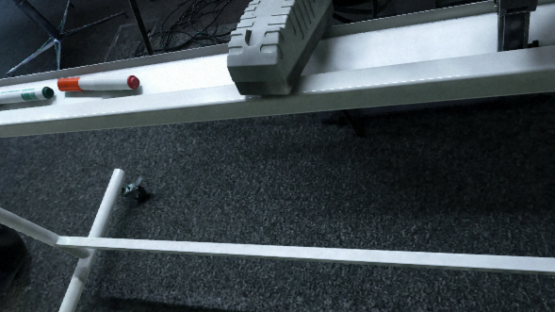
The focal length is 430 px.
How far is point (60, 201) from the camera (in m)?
1.521
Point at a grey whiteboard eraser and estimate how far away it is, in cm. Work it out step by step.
Location: (253, 56)
Edges: (244, 14), (312, 54)
Span in pixels = √((312 - 244)² + (54 - 14)²) = 79 px
True span ≈ 7.4 cm
Distance = focal length × true span / span in pixels = 430 × 7.4 / 79 = 40.3 cm
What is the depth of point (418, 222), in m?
1.024
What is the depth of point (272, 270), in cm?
110.5
